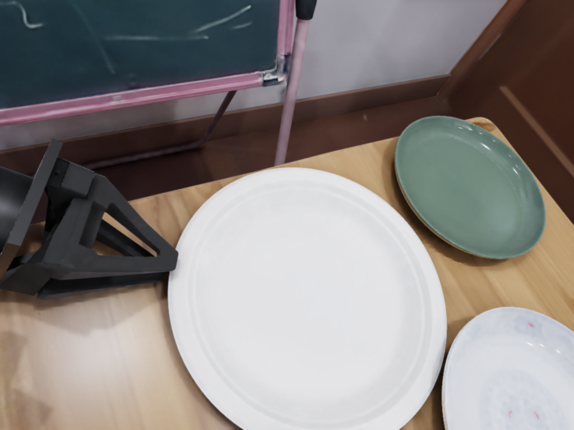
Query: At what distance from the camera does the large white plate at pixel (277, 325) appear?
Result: 0.313 metres
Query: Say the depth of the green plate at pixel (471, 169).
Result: 0.451 metres
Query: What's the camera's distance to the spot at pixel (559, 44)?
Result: 1.232 metres
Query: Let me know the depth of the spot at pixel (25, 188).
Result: 0.224 metres
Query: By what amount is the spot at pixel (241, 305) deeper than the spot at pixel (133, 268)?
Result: 0.057 metres
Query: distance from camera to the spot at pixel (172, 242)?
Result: 0.325 metres
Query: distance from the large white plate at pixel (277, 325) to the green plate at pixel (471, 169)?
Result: 0.295 metres
